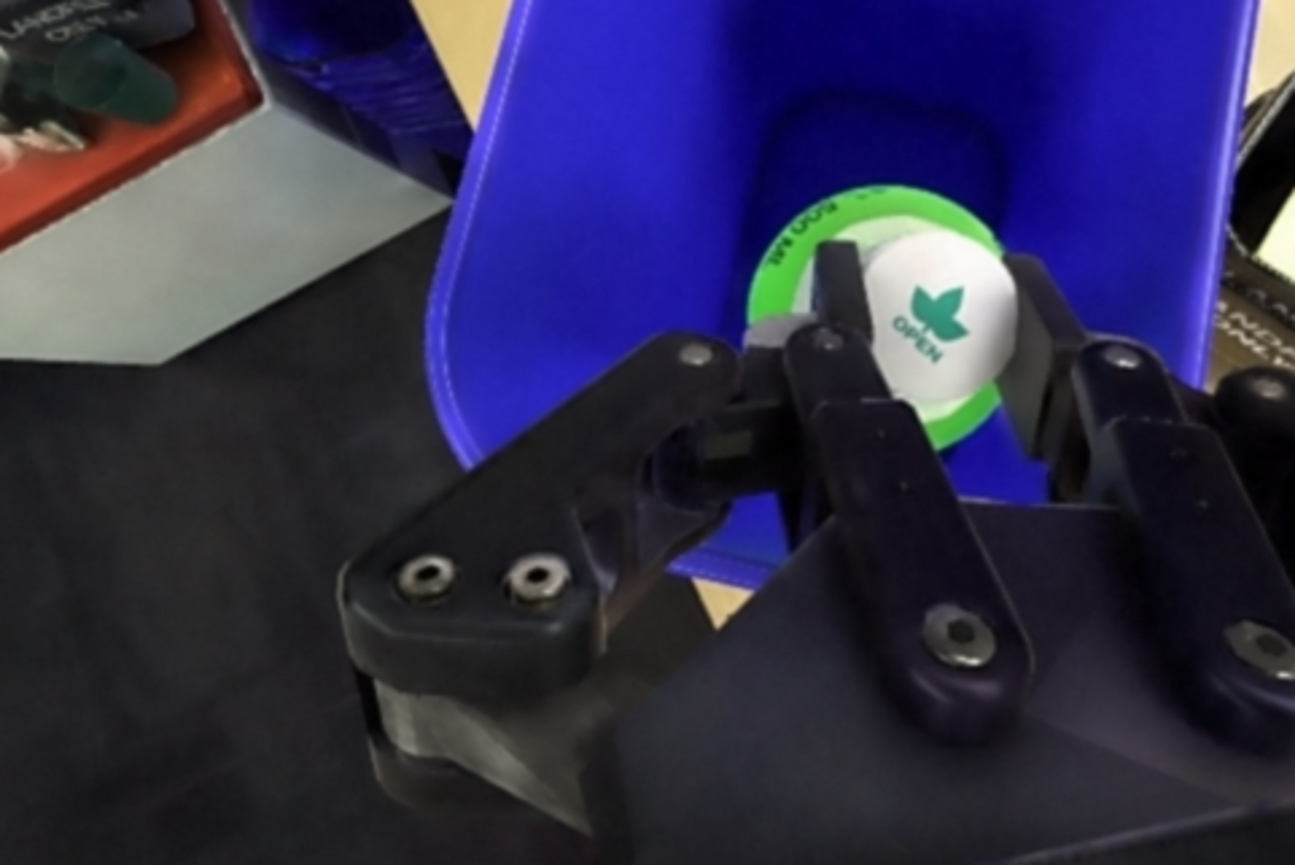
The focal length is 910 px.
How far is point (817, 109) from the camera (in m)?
0.563
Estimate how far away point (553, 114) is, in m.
0.281
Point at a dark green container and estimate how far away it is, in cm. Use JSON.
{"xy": [87, 74], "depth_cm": 88.4}
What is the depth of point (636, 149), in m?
0.356
